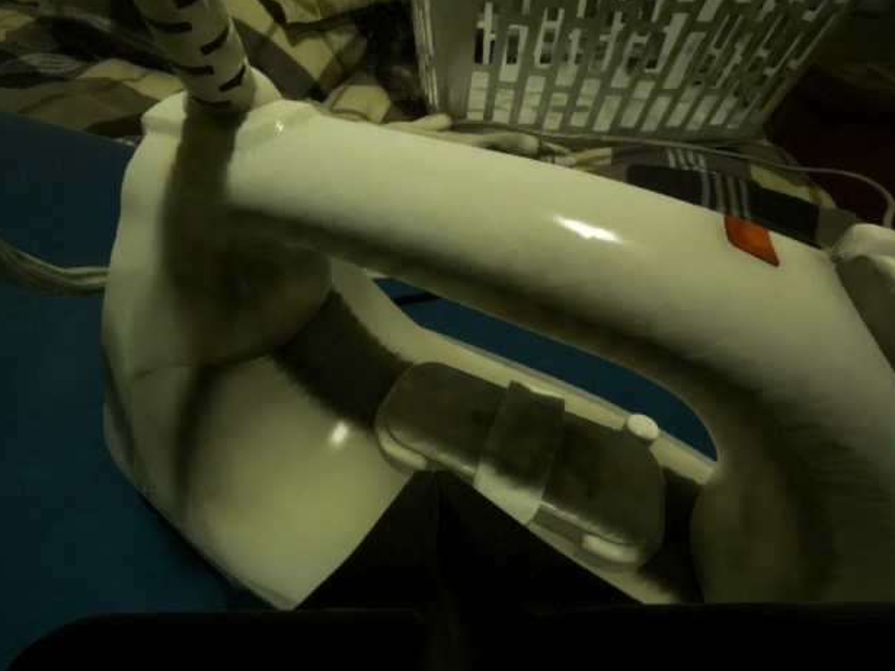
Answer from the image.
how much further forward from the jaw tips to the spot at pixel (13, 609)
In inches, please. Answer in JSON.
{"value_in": 0.8}
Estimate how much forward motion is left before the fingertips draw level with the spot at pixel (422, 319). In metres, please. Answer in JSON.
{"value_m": 0.131}
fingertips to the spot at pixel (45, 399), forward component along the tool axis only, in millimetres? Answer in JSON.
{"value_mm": 79}
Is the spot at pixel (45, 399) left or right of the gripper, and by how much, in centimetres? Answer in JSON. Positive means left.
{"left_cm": 15.2}
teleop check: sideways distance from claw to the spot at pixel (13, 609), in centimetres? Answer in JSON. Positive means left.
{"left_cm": 12.0}
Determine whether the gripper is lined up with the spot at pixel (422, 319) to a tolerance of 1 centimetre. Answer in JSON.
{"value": false}
